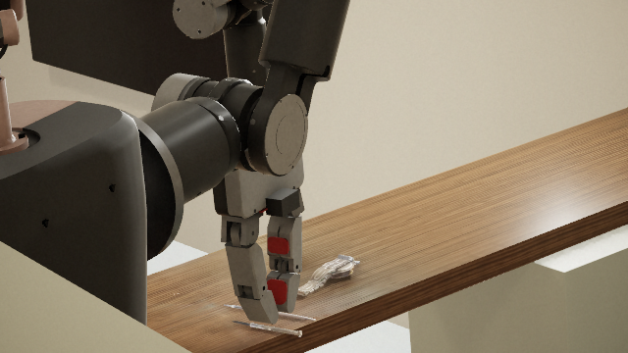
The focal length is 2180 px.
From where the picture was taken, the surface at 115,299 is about 2.08 meters away.
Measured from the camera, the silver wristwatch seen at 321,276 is 2.89 meters away.
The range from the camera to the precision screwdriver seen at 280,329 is 2.75 meters.
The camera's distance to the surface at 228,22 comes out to 2.54 meters.
